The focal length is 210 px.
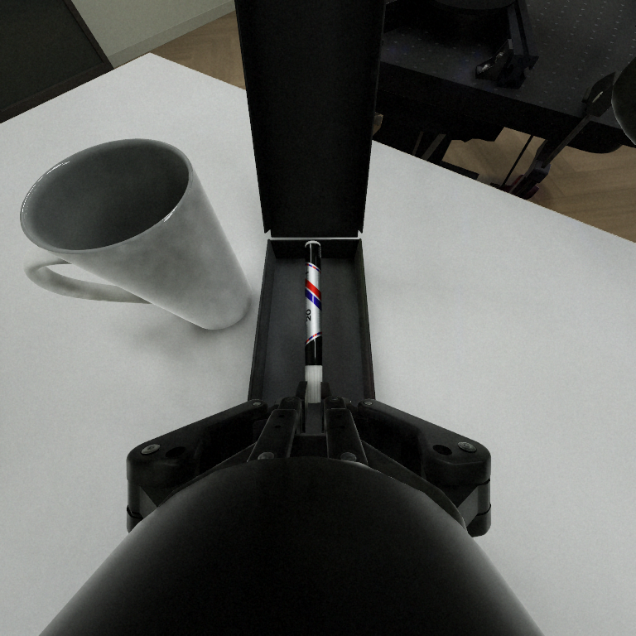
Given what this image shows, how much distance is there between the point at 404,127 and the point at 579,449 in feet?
1.79

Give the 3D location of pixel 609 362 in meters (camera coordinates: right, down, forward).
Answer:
(0.277, 0.042, 0.197)

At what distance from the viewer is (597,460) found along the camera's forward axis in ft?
0.55

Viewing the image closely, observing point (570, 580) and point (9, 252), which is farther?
point (9, 252)

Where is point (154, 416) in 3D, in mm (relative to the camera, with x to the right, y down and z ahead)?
(-145, 87, 184)

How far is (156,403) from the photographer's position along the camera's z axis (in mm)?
188

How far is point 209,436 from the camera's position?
0.09 metres

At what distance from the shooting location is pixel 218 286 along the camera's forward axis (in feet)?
0.52

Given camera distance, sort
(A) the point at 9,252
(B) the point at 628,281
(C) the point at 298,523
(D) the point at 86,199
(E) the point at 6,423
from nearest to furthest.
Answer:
(C) the point at 298,523 < (D) the point at 86,199 < (E) the point at 6,423 < (B) the point at 628,281 < (A) the point at 9,252

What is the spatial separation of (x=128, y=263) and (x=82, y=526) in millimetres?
209

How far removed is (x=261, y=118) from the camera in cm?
16.5

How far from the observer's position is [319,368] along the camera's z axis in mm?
166

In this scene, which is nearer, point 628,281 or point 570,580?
point 570,580

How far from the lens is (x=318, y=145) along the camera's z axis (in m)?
0.17

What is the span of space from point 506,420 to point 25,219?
343 millimetres

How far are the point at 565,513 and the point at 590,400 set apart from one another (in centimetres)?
9.7

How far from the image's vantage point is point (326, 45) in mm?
145

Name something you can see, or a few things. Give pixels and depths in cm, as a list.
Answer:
- black hex key box (327,47): 14.5 cm
- white mug (120,195): 14.0 cm
